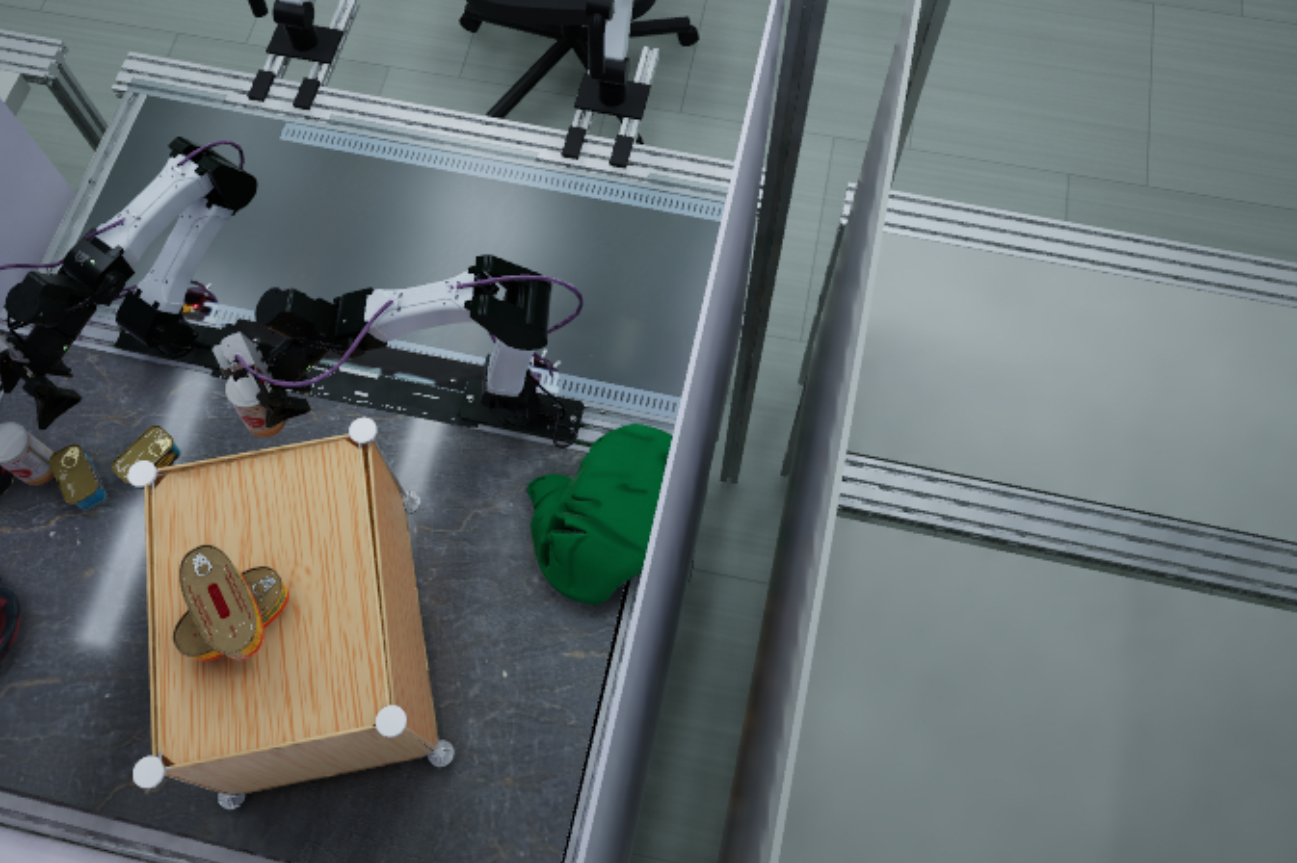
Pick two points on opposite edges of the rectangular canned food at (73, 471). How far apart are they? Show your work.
Actual span ≈ 10.6 cm
Endpoints: (63, 448), (90, 508)
Span in pixels = √((90 − 63)² + (508 − 448)²) = 66 px
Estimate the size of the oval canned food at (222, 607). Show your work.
Actual span ≈ 15.7 cm
Endpoints: (193, 549), (248, 658)
Span in pixels = √((248 − 193)² + (658 − 549)²) = 122 px
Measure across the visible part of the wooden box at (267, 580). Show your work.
Actual span ≈ 47.4 cm
Endpoints: (250, 450), (296, 783)
Span in pixels = √((296 − 250)² + (783 − 450)²) = 336 px
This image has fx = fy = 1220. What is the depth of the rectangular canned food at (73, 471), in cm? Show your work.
Distance from the camera = focal length × actual span ÷ span in pixels = 1220 × 10.6 ÷ 66 = 195.9 cm
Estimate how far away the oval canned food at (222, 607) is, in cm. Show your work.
Distance from the camera = focal length × actual span ÷ span in pixels = 1220 × 15.7 ÷ 122 = 157.0 cm
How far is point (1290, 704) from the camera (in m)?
1.82
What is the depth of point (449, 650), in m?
1.87
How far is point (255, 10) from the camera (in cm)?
212.0
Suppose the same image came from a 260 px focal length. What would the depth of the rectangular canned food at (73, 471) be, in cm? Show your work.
Distance from the camera = focal length × actual span ÷ span in pixels = 260 × 10.6 ÷ 66 = 41.8 cm
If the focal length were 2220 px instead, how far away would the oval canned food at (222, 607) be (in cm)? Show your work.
Distance from the camera = focal length × actual span ÷ span in pixels = 2220 × 15.7 ÷ 122 = 285.7 cm
